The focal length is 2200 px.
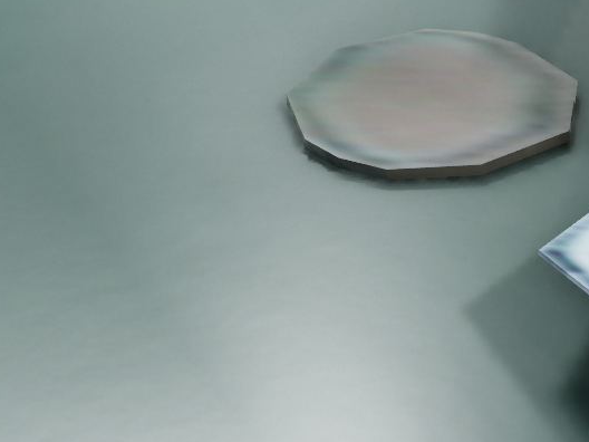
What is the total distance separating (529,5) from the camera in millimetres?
398

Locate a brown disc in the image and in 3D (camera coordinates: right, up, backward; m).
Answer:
(432, 98), at (0.023, 0.020, -0.363)

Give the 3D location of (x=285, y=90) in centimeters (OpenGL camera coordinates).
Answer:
(-0.2, 2.2, -37.4)

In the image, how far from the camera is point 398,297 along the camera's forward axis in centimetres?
31.7

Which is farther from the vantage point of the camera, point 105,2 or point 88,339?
point 105,2

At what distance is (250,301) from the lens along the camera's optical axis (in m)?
0.318

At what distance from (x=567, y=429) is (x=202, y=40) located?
0.131m

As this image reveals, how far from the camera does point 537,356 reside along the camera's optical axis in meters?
0.302

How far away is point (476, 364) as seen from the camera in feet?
0.990

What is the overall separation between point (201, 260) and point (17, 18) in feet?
0.310

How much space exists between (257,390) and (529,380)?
0.037m

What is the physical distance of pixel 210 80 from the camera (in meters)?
0.379

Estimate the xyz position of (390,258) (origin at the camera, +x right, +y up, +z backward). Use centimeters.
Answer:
(1.4, -0.6, -32.6)

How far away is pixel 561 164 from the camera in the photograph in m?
0.347

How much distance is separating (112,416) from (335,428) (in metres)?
0.030

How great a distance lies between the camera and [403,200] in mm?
341
